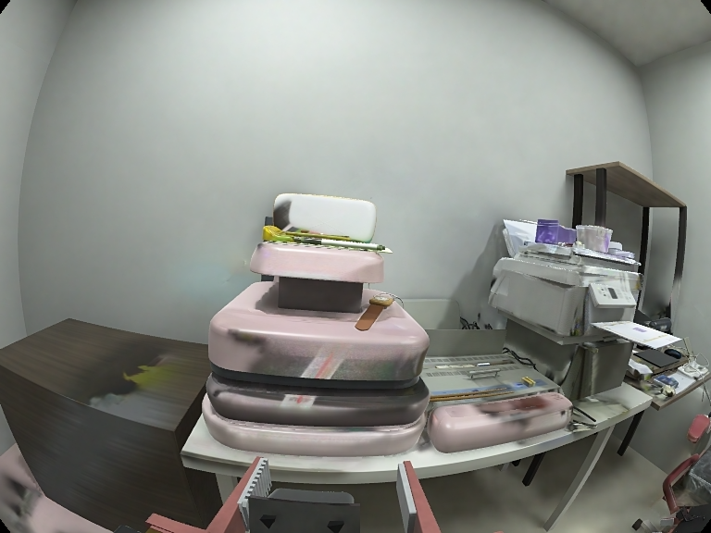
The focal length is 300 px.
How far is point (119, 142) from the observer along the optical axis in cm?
79.2

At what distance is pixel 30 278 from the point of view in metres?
0.781

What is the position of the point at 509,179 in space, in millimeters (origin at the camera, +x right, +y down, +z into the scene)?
(574, -323, 988)

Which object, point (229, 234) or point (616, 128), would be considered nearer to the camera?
point (229, 234)

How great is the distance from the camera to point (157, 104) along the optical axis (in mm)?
796

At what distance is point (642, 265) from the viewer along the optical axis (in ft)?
3.682

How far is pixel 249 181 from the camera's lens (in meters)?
0.882

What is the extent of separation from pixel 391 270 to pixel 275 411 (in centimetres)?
64.7

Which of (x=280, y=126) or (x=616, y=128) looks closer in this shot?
(x=280, y=126)

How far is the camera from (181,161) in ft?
2.758

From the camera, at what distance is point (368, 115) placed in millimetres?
899

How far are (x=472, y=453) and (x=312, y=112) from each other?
100.4 centimetres

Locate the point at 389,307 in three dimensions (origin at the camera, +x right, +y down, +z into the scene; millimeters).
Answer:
(68, 83, 595)

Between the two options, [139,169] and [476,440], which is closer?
[476,440]

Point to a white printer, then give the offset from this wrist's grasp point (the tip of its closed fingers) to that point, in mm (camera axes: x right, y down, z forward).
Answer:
(562, 313), offset (508, -2, 461)

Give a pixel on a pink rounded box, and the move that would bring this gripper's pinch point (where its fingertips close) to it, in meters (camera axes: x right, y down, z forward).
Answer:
[542,417], offset (0.384, 0.186, 0.327)

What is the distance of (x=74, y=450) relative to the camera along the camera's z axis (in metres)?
0.443

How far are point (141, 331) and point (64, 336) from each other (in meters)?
0.320

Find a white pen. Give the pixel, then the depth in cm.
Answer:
(325,241), 50.0 cm

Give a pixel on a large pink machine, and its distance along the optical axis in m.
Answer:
[337,399], 0.427 m

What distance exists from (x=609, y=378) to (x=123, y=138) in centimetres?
177.1

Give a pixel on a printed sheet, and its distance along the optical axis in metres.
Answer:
(618, 328), 0.523 metres
